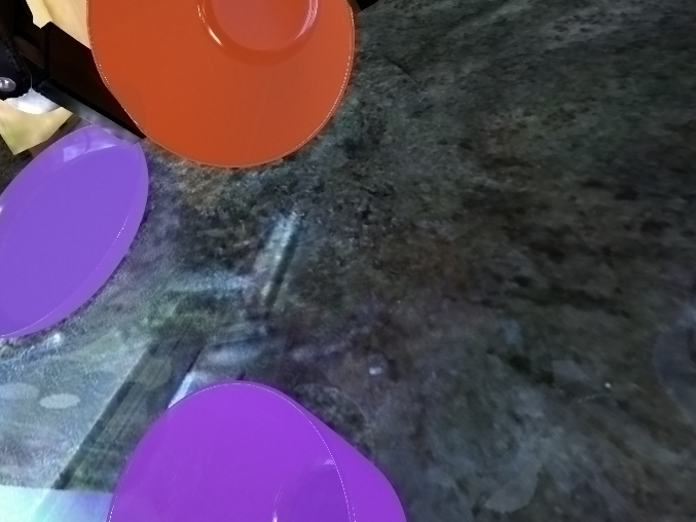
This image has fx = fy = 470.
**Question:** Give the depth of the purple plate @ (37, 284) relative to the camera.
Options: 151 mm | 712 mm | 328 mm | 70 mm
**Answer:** 328 mm

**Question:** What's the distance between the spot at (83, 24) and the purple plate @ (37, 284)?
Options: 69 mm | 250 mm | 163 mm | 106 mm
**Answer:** 250 mm

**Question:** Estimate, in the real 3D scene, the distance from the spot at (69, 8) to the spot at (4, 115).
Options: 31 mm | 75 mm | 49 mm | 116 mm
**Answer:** 116 mm

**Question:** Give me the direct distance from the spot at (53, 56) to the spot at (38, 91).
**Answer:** 11 mm

